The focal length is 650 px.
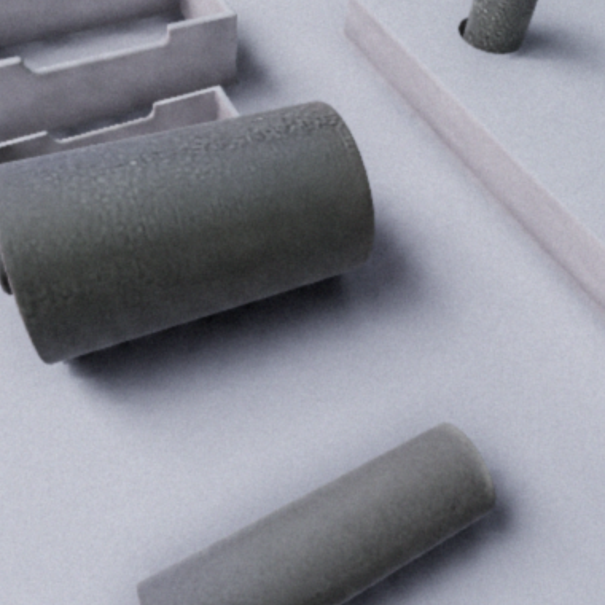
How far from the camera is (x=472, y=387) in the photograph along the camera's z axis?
0.12 meters

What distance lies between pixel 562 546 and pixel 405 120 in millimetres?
103

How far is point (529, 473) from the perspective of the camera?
112 millimetres

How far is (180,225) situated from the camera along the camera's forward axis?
3.93 inches

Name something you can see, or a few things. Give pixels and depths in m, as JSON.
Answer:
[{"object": "thin grey cylinder", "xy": [389, 521], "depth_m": 0.092}, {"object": "large grey cylinder", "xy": [172, 225], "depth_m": 0.100}]

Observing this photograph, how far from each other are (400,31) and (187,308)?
0.319ft

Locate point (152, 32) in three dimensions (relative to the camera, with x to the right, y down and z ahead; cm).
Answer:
(-4.1, -7.4, 17.3)

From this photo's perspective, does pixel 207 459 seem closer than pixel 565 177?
Yes

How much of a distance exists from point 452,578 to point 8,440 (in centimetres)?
7.4

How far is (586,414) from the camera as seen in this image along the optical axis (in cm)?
11.8

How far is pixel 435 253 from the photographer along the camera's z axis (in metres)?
0.14

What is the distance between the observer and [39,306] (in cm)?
9.6

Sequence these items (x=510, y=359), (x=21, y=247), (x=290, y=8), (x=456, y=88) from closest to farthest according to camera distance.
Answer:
(x=21, y=247) < (x=510, y=359) < (x=456, y=88) < (x=290, y=8)

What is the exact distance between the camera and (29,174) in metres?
0.10

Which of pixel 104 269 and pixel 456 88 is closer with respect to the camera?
pixel 104 269

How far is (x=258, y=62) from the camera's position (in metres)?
0.17

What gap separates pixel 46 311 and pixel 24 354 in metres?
0.03

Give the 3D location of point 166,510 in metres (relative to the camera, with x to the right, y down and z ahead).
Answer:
(-0.021, 0.032, 0.106)
